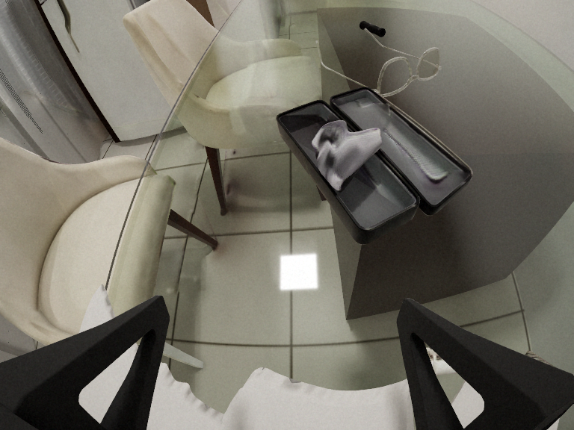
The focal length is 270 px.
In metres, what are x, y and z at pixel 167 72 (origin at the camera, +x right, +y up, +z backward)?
(-0.364, 0.432, -0.702)

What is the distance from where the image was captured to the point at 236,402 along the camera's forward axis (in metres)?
0.157

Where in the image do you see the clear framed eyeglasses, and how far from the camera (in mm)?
[392, 74], 299 mm

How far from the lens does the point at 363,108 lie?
29.7 centimetres

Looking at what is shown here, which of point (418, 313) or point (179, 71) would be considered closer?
point (418, 313)

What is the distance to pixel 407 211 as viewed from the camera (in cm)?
20.1

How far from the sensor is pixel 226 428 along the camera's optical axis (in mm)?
147

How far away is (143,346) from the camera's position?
0.089 m

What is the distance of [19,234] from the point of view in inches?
22.29

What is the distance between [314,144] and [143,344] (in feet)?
0.687

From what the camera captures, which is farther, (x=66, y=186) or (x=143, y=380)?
(x=66, y=186)

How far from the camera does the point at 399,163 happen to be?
244 millimetres

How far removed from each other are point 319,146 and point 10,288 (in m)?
0.895

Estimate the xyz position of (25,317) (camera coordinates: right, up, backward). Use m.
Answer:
(-0.715, -0.280, -0.467)

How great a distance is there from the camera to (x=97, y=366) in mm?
56

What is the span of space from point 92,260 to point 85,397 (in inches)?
22.55

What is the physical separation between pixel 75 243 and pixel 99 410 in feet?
2.289

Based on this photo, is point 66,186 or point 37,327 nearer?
point 37,327
